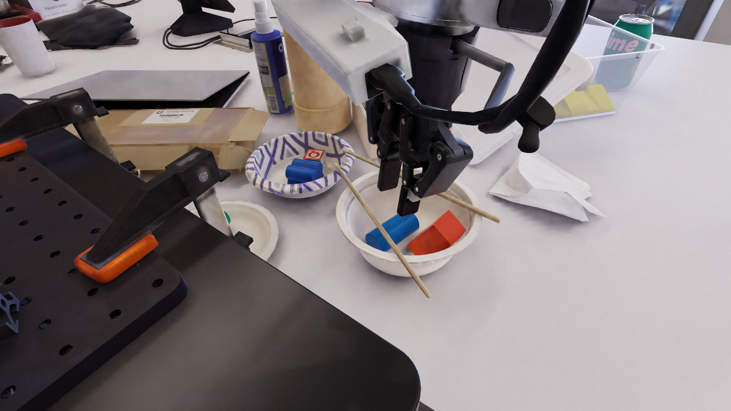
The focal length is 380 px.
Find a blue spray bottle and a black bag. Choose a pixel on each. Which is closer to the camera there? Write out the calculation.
Blue spray bottle: at (270, 71), depth ≈ 65.5 cm
Black bag: at (100, 31), depth ≈ 106.4 cm
Depths: 65.5 < 106.4
Closer: blue spray bottle
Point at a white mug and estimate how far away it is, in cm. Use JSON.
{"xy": [32, 49], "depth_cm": 87.9}
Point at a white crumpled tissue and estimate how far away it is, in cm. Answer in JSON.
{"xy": [543, 177], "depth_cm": 48.5}
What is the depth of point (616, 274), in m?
0.41
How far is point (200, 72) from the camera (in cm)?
81.8
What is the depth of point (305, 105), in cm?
61.5
